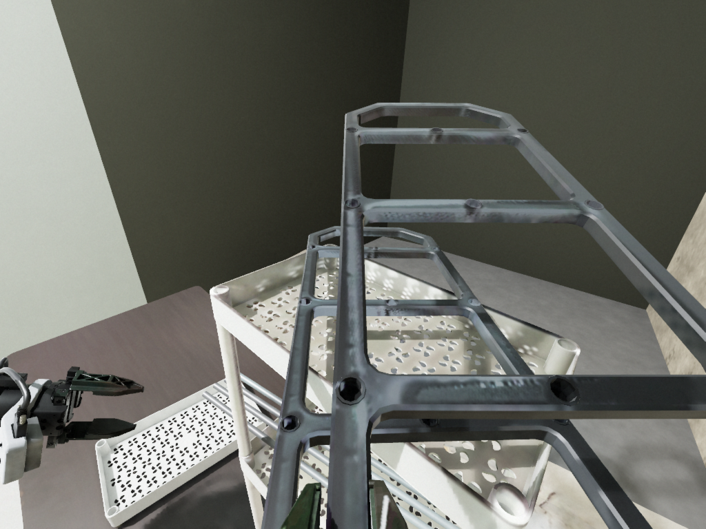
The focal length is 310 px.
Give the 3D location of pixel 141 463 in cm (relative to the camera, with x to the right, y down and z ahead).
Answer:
(-44.3, 41.7, 65.2)

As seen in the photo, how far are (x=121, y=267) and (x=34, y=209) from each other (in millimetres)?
414

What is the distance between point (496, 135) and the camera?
0.971 ft

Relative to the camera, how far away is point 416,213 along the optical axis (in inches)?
8.17

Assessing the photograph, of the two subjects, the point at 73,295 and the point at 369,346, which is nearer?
the point at 369,346

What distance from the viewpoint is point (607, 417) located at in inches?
4.76

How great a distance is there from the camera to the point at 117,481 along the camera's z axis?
24.45 inches

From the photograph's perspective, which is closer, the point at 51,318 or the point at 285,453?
the point at 285,453

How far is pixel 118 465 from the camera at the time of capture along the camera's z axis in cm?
64.7

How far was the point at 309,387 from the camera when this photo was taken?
0.236 meters

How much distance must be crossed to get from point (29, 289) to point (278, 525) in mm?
1830

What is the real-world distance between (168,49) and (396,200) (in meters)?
1.770

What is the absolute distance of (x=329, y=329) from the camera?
1.566 ft

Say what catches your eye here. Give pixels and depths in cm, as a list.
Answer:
- grey rod (431, 513): 38.7 cm
- white perforated panel (109, 472): 63.3 cm

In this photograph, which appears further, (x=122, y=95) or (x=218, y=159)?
(x=218, y=159)

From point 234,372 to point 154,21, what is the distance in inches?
67.52

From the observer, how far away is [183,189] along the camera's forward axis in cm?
168.2

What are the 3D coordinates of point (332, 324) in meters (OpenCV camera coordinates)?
(-0.021, 0.063, 0.325)
